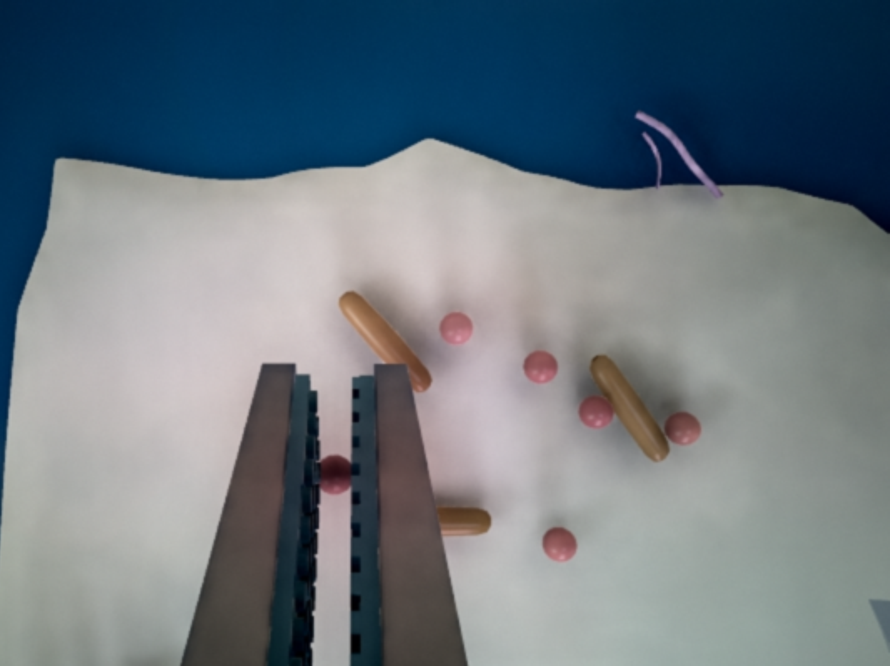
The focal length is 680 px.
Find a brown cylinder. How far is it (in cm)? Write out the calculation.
Position in the image: (398, 349)
Edges: (342, 293), (427, 389)
Span in pixels = sqrt((427 - 342)^2 + (389 - 293)^2) = 128 px
Physical span ≈ 2.3 cm
Distance = focal length * physical span / span in pixels = 680 * 2.3 / 128 = 12.2 cm
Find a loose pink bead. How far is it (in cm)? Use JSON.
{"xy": [680, 426], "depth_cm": 12.4}
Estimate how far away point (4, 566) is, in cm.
13.0
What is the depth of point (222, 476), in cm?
13.1
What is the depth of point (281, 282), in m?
0.130
